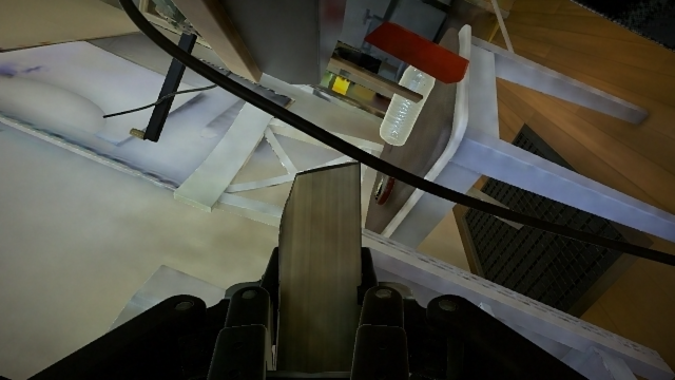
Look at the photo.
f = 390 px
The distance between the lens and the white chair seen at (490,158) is 615 millimeters.
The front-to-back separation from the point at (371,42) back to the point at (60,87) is 979 millimeters.
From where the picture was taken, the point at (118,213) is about 954 millimeters away.
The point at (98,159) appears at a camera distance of 1087 millimeters.
